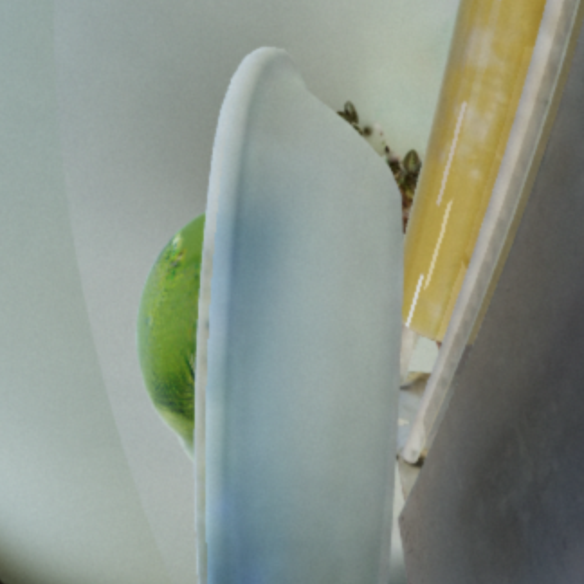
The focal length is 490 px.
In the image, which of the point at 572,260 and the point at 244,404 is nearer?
the point at 244,404

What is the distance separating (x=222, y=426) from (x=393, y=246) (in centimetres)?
3.0

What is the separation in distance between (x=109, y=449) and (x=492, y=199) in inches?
56.85

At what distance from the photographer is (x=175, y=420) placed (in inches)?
3.26

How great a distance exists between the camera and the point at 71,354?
1.197 m

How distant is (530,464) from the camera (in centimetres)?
18.4

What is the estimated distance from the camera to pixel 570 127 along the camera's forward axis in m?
0.176

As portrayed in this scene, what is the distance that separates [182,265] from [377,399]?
0.152 feet

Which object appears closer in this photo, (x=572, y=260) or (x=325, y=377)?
(x=325, y=377)

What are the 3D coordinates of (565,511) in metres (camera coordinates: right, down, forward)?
(0.104, 0.082, 0.152)

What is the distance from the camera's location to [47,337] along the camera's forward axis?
3.847 feet

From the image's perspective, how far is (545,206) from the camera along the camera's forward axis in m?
0.197

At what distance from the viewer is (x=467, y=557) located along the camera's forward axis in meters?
0.231

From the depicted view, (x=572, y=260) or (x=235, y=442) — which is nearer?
(x=235, y=442)

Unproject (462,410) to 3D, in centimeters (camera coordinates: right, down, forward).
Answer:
(10.2, 6.9, 27.2)

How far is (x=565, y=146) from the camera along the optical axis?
0.181m

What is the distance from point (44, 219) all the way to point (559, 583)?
109.4 cm
